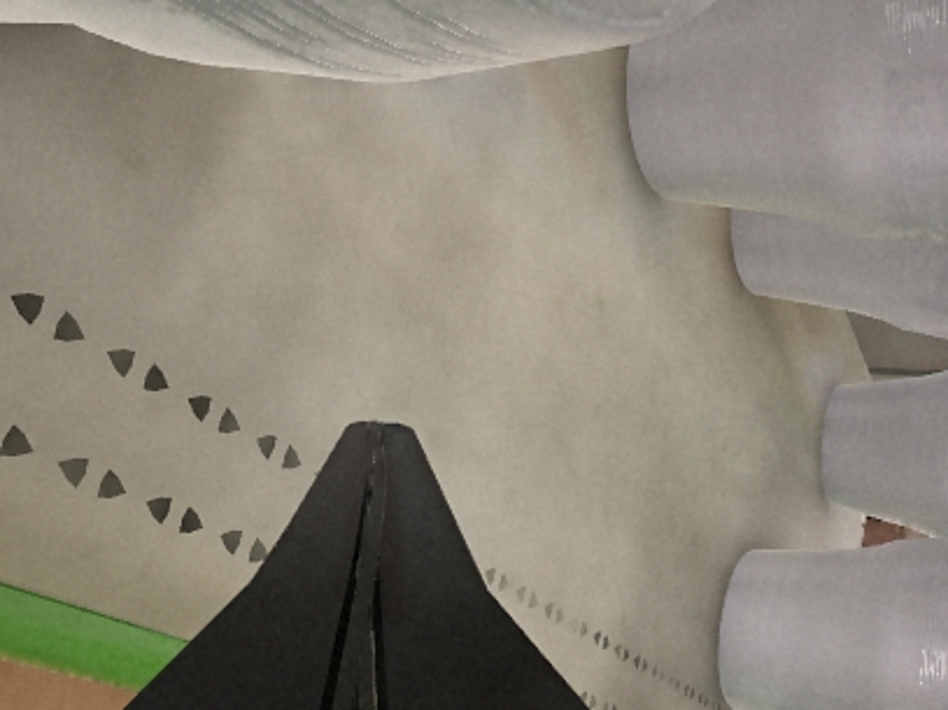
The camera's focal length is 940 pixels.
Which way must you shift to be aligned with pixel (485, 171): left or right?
right

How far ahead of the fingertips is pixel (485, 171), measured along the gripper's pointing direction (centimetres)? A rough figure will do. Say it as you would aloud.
twenty-two centimetres

